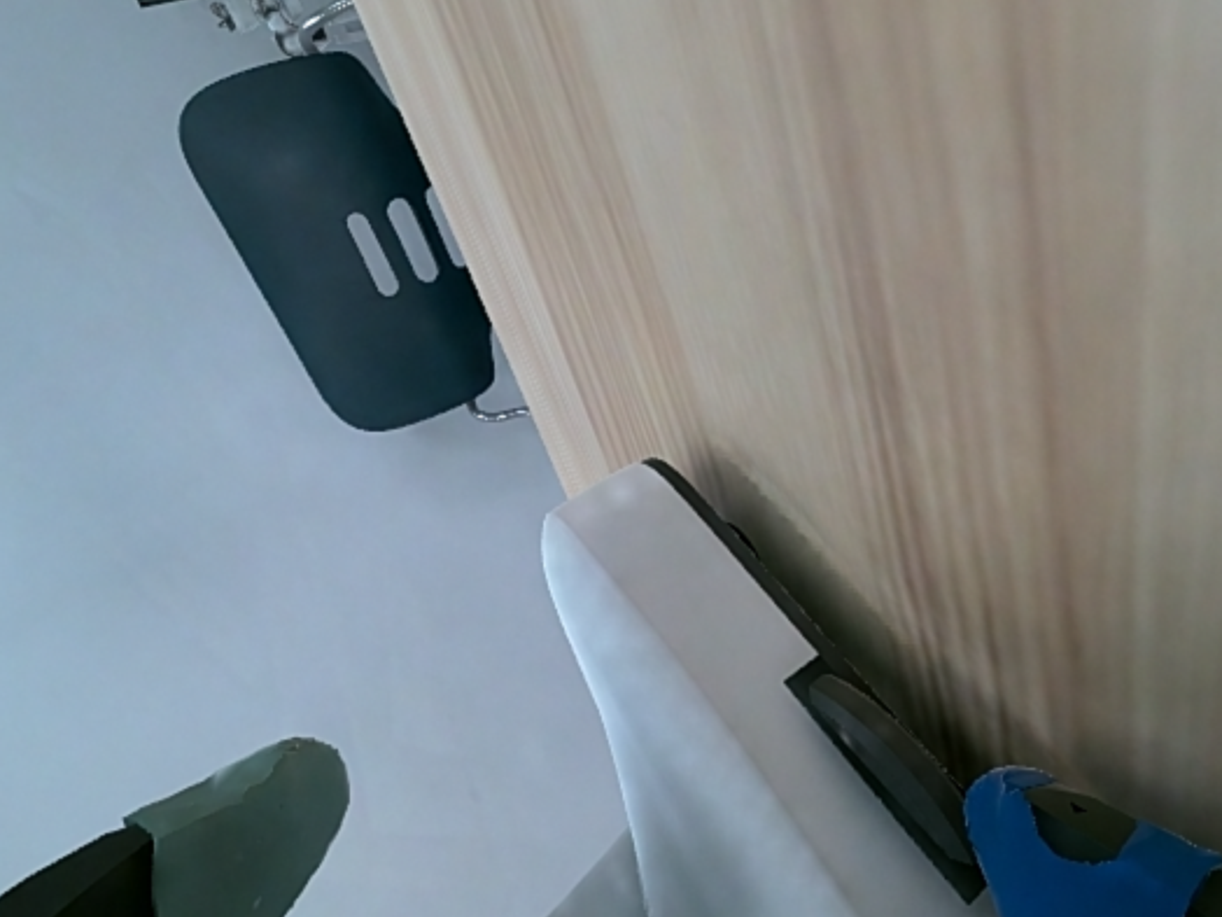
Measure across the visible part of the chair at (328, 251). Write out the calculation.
True size ≈ 23.5 cm
Opposite edges: (257, 283), (428, 208)
Size in pixels = sqrt((428 - 257)^2 + (283 - 208)^2) = 187 px
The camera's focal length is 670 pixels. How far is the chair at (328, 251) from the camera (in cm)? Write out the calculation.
Distance = focal length * true size / size in pixels = 670 * 23.5 / 187 = 84.2 cm
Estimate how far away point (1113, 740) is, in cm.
9.8
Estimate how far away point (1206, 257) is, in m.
0.060
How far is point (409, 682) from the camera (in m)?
0.897
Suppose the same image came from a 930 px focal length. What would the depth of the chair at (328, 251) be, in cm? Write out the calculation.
Distance = focal length * true size / size in pixels = 930 * 23.5 / 187 = 116.9 cm
